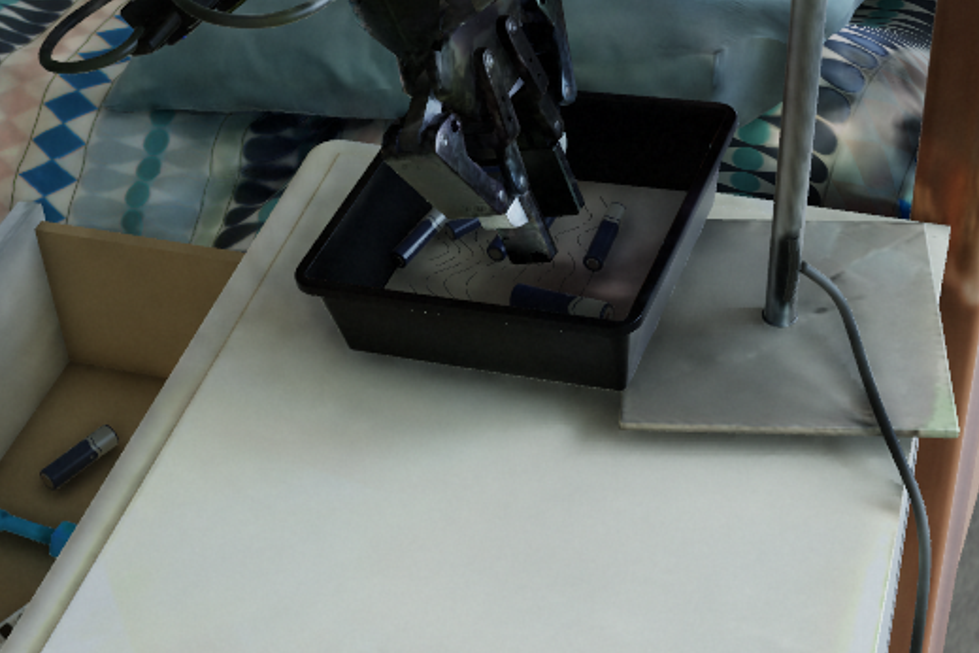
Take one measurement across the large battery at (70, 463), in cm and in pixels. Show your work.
Actual size ≈ 5.1 cm
Edge pixels: (45, 482), (114, 430)
Apparent size = √((114 − 45)² + (482 − 430)²) = 86 px
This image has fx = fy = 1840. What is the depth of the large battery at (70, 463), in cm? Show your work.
Distance from the camera = focal length × actual size ÷ apparent size = 1840 × 5.1 ÷ 86 = 109.1 cm
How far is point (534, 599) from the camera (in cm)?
76.0
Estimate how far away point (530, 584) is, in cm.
76.7
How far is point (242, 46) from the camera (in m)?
1.123
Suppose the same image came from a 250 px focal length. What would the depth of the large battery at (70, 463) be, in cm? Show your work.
Distance from the camera = focal length × actual size ÷ apparent size = 250 × 5.1 ÷ 86 = 14.8 cm
